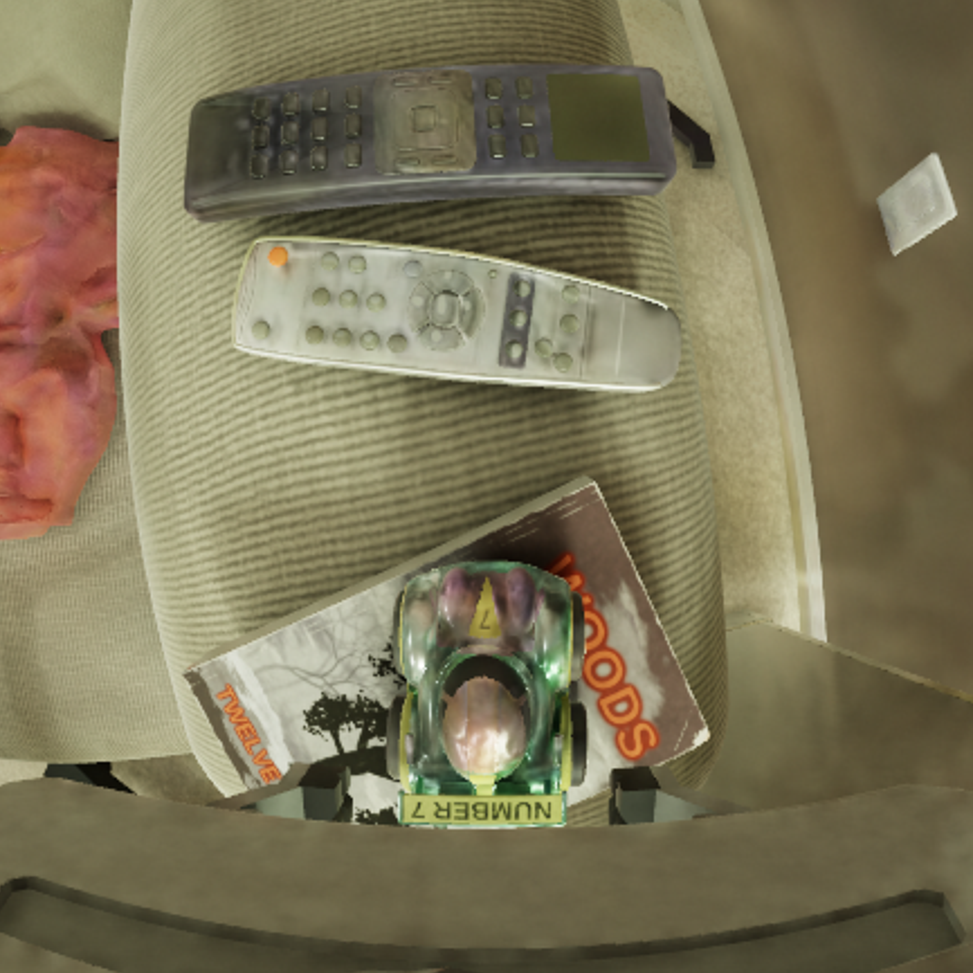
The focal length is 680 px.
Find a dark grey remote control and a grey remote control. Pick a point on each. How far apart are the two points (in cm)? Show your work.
Dark grey remote control: pixel (299, 140), depth ≈ 23.3 cm
Grey remote control: pixel (401, 315), depth ≈ 23.6 cm
Gap in the image plane ≈ 8.2 cm
Depth gap = 23.6 - 23.3 = 0.3 cm
Total distance = √(gap in the image plane² + depth gap²) = √(8.2² + 0.3²) = 8.2 cm
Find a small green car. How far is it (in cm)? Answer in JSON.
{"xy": [468, 708], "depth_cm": 17.8}
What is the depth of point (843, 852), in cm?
8.9
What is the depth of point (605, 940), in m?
0.075
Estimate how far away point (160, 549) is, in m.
0.309
